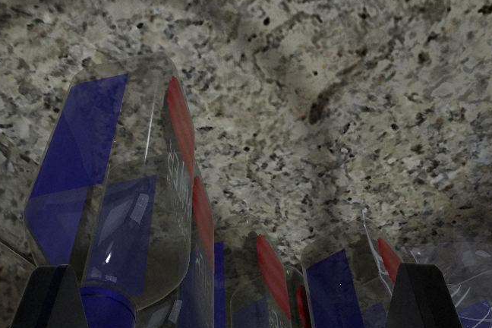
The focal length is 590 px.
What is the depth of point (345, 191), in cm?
40.2
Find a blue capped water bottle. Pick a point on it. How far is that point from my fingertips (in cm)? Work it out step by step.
Where the fingertips would meet: at (236, 283), depth ~ 10.8 cm
Blue capped water bottle: at (108, 147), depth ~ 25.5 cm
Forward = object depth - fingertip depth = 25.5 - 10.8 = 14.7 cm
Right of the fingertips ~ -5.8 cm
Down from the fingertips ~ -3.6 cm
Distance = sqrt(forward**2 + right**2 + down**2) = sqrt(14.7**2 + (-5.8)**2 + (-3.6)**2) = 16.2 cm
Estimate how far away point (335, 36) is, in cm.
33.1
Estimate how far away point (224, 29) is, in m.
0.325
